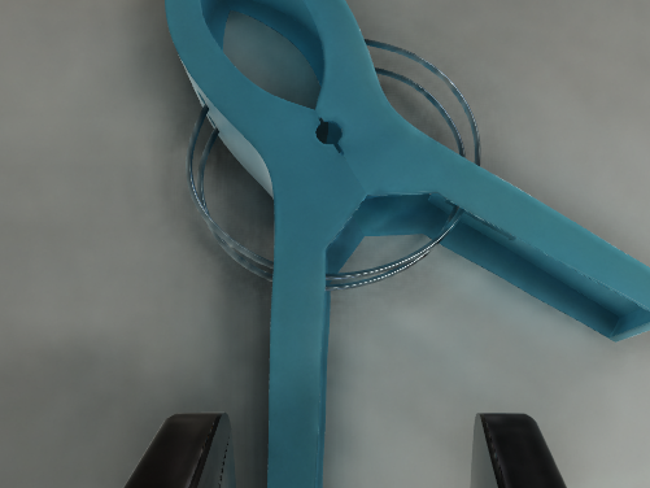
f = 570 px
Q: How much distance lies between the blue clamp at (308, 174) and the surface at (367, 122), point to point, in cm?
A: 1.5 centimeters.
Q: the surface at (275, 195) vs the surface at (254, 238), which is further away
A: The surface at (254, 238).
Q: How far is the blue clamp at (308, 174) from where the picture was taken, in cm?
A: 10.2 centimeters.
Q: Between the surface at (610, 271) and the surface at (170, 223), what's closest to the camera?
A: The surface at (610, 271).
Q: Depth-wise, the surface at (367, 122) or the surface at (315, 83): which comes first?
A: The surface at (367, 122).
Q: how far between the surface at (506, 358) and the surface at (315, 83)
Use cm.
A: 7.5 centimeters.
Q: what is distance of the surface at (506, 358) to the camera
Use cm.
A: 11.2 centimeters.
